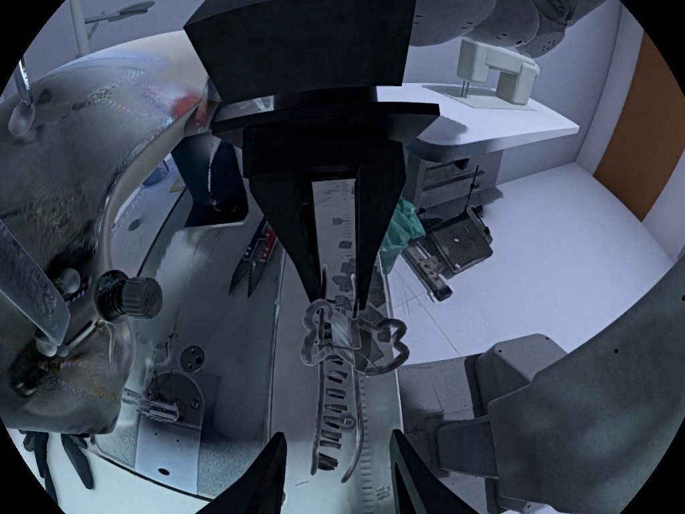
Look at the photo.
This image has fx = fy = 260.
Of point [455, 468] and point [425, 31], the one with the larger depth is point [455, 468].
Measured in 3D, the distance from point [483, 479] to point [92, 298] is 81 cm.
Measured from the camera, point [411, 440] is 52 cm away.
